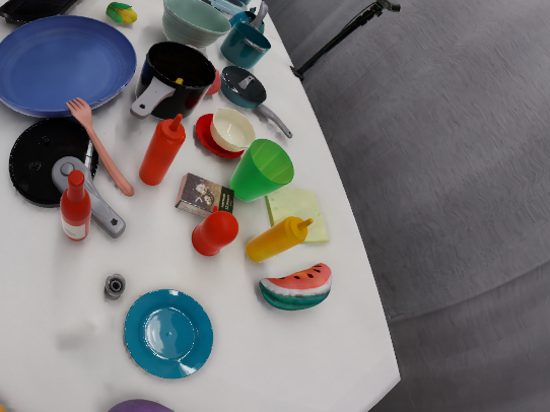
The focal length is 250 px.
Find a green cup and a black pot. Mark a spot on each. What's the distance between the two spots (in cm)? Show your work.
Green cup: at (250, 183), depth ≈ 33.8 cm
Black pot: at (186, 64), depth ≈ 37.6 cm
Offset in the image plane ≈ 23.9 cm
Depth offset = 37.6 − 33.8 = 3.8 cm
Distance = √(offset in the image plane² + depth offset²) = √(23.9² + 3.8²) = 24.2 cm
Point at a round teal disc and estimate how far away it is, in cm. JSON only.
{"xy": [172, 334], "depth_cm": 22.0}
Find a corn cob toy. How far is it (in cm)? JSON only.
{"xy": [126, 15], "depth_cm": 36.4}
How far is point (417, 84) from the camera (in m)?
0.694
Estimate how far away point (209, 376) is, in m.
0.219
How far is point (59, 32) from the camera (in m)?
0.258
